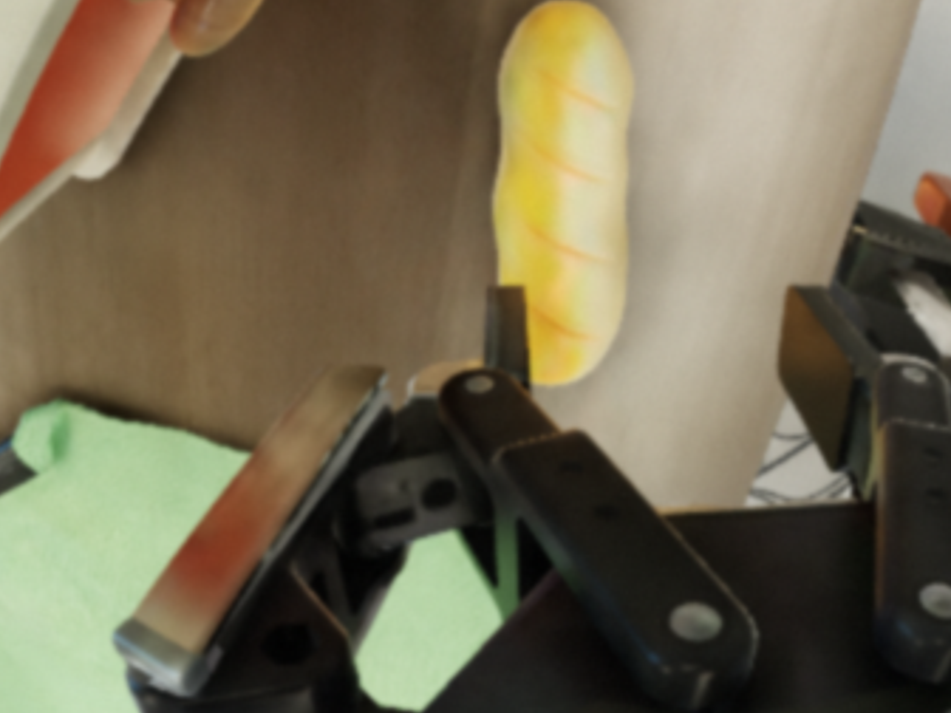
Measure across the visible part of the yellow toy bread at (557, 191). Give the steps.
Physical size ≈ 3.0 cm
Opposite edges: (495, 190), (624, 194)
Apparent size = √((624 − 495)² + (194 − 190)²) = 129 px
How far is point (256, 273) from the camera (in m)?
0.22
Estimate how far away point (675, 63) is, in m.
0.19
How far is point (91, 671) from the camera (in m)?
0.32
